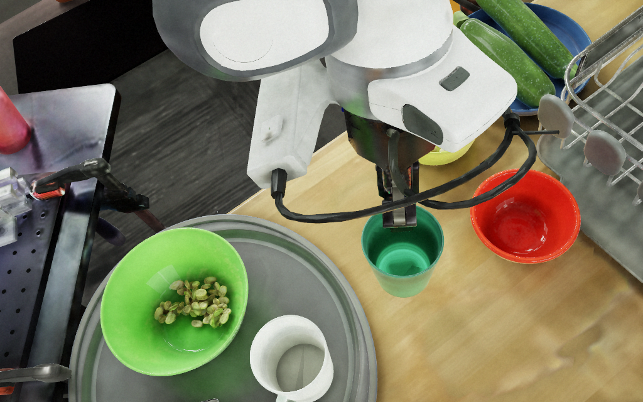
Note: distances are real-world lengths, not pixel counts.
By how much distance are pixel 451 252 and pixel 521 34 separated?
305 millimetres

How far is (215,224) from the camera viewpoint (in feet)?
2.214

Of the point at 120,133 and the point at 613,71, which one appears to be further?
the point at 120,133

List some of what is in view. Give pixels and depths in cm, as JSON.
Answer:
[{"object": "grey dish rack", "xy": [627, 29], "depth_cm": 61.4}, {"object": "white mug", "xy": [295, 357], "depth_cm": 58.6}]

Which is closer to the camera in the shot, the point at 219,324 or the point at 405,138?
the point at 405,138

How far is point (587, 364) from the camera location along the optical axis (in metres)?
0.546

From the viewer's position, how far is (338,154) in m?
0.710

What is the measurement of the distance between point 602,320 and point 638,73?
0.306 m

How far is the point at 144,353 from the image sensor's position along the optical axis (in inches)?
22.93

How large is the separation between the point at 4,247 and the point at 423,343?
529mm

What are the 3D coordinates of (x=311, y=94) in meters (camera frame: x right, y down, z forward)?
(-0.007, -0.078, 0.404)

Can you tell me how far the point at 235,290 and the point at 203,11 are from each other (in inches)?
15.39

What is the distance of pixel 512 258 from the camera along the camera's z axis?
0.555 m

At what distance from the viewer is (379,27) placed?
1.063ft

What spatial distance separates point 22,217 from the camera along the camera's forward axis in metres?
0.716

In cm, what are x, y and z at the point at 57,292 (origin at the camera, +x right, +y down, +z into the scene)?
(-32.0, 11.1, 66.9)

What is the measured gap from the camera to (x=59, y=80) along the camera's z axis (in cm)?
192.7

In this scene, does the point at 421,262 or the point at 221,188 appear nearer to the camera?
the point at 421,262
